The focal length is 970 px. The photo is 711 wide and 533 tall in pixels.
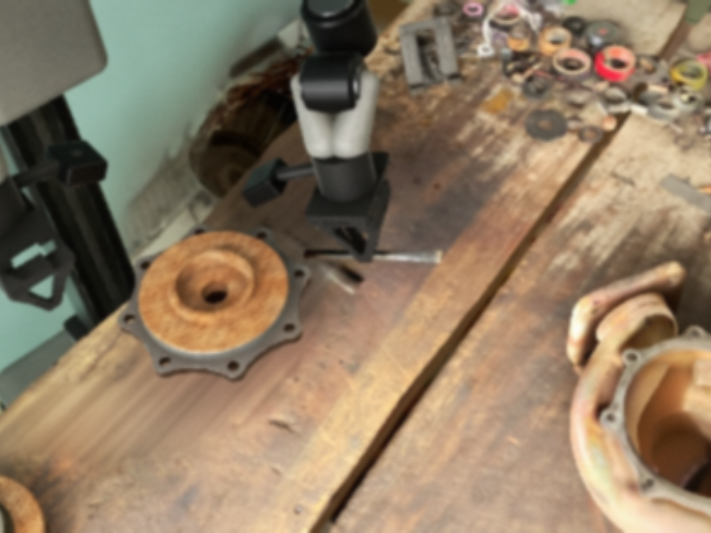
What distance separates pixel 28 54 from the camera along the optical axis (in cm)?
112.9

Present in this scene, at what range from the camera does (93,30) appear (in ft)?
3.845

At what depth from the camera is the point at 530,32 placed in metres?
1.289

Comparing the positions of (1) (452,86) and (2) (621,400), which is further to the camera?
(1) (452,86)

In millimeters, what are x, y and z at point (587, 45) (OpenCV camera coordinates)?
(312, -297, 1284)

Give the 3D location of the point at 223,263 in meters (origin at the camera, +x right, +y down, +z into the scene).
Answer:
(-0.136, -0.003, 1.003)

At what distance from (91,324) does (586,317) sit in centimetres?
106.0

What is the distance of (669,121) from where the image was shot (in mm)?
1194

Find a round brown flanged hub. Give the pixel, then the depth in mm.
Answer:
(206, 284), 992 mm

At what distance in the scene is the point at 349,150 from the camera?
0.910 meters

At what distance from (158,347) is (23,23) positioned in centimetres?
41.9

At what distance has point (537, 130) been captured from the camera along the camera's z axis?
1.194m

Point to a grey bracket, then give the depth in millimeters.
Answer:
[434, 60], 1262 millimeters

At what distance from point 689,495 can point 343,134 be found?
442 millimetres

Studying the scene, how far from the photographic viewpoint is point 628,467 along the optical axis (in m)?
0.823

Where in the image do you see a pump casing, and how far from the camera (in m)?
[639,433], 0.889 m

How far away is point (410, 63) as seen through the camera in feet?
4.127

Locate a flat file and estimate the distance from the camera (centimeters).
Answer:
[421,256], 100.9 centimeters

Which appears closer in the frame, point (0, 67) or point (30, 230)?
point (30, 230)

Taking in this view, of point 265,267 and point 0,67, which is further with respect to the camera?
point 0,67

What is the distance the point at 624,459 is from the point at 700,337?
143mm
